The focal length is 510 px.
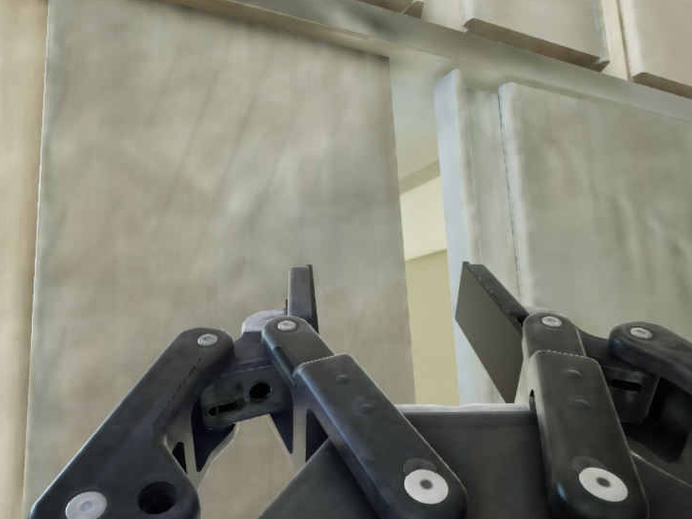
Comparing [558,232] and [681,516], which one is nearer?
[681,516]

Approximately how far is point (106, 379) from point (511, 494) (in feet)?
0.477

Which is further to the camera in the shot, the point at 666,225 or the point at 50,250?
the point at 666,225

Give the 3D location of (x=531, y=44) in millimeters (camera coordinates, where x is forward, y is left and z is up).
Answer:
(324, -112, 132)

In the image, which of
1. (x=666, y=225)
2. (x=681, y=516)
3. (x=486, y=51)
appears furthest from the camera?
(x=666, y=225)

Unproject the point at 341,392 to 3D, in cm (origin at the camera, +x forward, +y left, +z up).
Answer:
(9.1, 0.1, -2.4)

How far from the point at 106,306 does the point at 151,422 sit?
107 millimetres

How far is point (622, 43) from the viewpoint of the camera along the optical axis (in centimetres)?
38.4

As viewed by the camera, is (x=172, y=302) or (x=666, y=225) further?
(x=666, y=225)

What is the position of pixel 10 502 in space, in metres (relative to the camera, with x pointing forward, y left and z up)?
(0.165, 0.115, -0.083)

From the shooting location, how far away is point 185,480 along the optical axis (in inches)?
3.02

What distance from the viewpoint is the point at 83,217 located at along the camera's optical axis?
181mm

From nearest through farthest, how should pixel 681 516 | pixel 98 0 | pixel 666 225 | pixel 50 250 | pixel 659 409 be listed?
pixel 681 516 < pixel 659 409 < pixel 50 250 < pixel 98 0 < pixel 666 225

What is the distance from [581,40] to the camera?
0.338 metres

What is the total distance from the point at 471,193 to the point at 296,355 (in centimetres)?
18.3

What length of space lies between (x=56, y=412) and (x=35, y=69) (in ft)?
0.439

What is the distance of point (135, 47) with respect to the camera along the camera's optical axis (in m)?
0.203

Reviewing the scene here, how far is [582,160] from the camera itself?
0.315 meters

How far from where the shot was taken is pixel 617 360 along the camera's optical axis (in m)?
0.123

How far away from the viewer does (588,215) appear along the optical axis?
309 millimetres

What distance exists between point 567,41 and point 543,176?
9.9 centimetres

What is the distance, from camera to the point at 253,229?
8.41 inches

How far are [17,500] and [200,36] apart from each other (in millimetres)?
194
